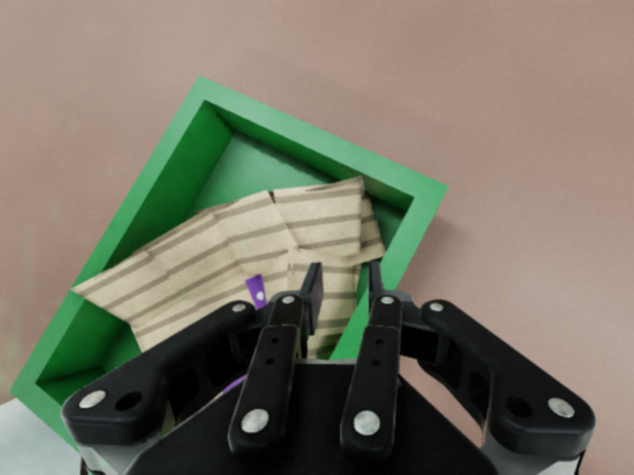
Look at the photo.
further back: pixel (x=467, y=308) or pixel (x=439, y=356) - Pixel (x=467, y=308).
further back: pixel (x=346, y=271) or pixel (x=244, y=185) - Pixel (x=244, y=185).
pixel (x=507, y=229) camera distance - 29.0 centimeters.
depth reading for pixel (x=206, y=246) - 31.6 centimeters.
distance from camera to pixel (x=346, y=230) - 29.1 centimeters.
distance pixel (x=346, y=230) to pixel (x=244, y=185) - 15.5 centimeters.
